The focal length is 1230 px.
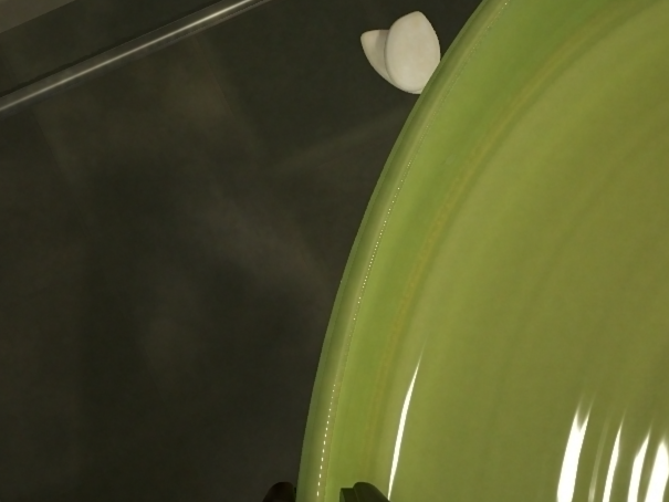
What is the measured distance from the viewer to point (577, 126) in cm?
13.6

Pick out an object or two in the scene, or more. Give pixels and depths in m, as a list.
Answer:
- seed (408, 62): 0.257 m

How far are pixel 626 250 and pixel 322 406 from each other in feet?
0.170

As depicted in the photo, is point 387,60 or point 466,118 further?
point 387,60

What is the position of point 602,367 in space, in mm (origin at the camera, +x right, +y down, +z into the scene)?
(28, 12, 131)

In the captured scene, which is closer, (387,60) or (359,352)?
(359,352)

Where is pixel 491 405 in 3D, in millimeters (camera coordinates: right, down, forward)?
(16, 16, 125)

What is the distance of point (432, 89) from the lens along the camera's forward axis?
0.106 meters

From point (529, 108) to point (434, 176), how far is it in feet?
0.056

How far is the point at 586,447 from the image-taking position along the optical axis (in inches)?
5.04

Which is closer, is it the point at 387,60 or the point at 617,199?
the point at 617,199

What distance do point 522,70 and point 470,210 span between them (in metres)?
0.016

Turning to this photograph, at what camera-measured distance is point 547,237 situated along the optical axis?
0.131 meters

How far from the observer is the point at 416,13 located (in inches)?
10.37

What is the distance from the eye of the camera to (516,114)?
132 mm

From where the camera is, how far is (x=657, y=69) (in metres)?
0.142

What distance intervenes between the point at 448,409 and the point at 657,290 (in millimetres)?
29

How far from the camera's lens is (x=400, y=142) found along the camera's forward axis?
104 millimetres
